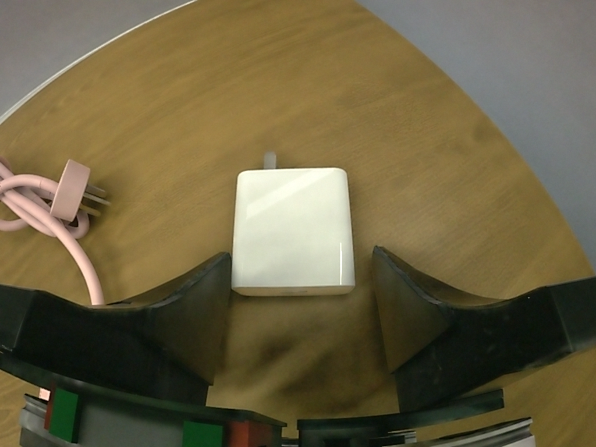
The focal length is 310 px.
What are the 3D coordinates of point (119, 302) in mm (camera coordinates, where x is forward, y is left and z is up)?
(81, 55, -24)

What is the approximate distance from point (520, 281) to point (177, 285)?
0.185m

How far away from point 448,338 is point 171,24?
337 mm

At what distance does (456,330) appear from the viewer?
0.064 metres

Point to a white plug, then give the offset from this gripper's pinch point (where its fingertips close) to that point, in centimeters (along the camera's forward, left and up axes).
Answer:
(299,243), offset (-1.4, 0.0, 0.2)

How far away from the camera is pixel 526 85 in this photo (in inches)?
6.89

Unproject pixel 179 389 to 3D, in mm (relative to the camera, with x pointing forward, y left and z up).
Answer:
(90, 41, -58)

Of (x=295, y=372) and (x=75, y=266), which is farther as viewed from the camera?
(x=75, y=266)

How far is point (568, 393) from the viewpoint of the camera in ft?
0.398

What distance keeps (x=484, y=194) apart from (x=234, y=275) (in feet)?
0.519

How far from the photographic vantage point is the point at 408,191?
173 millimetres

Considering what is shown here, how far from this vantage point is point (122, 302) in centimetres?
8.2

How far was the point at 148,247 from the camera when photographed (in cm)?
16.7

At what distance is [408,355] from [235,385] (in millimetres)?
92

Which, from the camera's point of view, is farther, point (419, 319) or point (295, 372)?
point (295, 372)

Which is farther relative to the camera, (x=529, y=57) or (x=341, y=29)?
(x=341, y=29)

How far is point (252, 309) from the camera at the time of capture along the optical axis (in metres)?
0.153

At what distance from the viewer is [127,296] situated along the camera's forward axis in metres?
0.157
